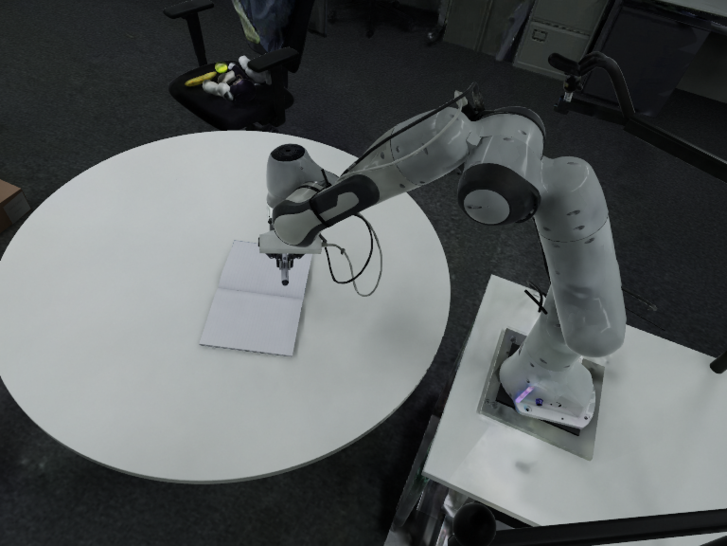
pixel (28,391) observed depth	3.6 feet
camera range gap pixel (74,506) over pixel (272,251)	1.7 feet
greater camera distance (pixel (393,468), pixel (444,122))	Pixel (393,468)
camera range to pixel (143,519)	5.3 feet
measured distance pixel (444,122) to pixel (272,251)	1.6 feet
